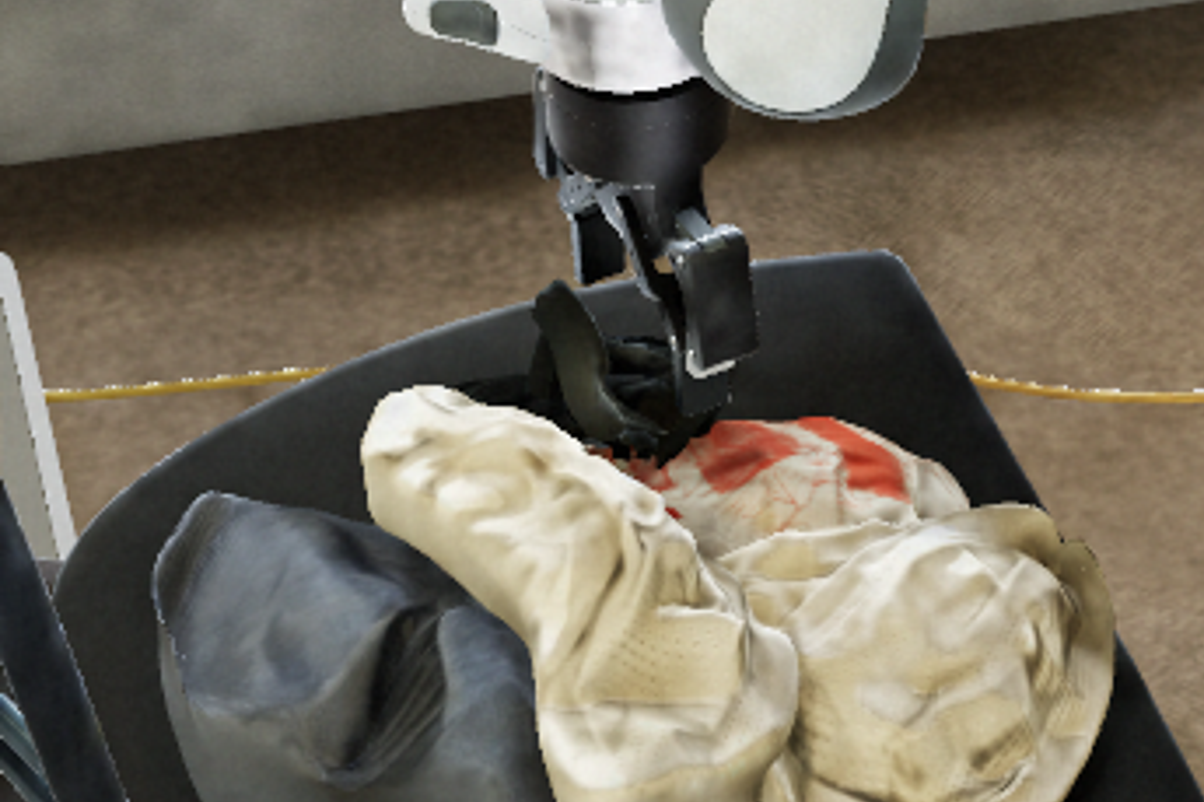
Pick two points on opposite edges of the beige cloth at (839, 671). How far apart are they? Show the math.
True span: about 27.5 cm
Edge pixels: (455, 580), (1098, 733)
Span in pixels = sqrt((1098 - 455)^2 + (733 - 580)^2) = 661 px
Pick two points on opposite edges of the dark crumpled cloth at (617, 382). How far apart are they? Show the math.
True span: about 8.3 cm
Edge pixels: (532, 317), (690, 437)
Span in pixels = sqrt((690 - 532)^2 + (437 - 317)^2) = 198 px
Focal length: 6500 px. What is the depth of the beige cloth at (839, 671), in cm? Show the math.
Depth = focal length * true span / span in pixels = 6500 * 27.5 / 661 = 270.4 cm
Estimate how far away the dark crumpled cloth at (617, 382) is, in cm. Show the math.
Depth = focal length * true span / span in pixels = 6500 * 8.3 / 198 = 272.5 cm
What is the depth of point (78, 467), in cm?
355.9
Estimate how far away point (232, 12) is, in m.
3.508
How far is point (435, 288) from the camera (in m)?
3.672
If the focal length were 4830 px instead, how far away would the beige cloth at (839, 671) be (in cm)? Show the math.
Depth = focal length * true span / span in pixels = 4830 * 27.5 / 661 = 200.9 cm
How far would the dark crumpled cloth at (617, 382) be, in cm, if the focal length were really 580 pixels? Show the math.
Depth = focal length * true span / span in pixels = 580 * 8.3 / 198 = 24.3 cm
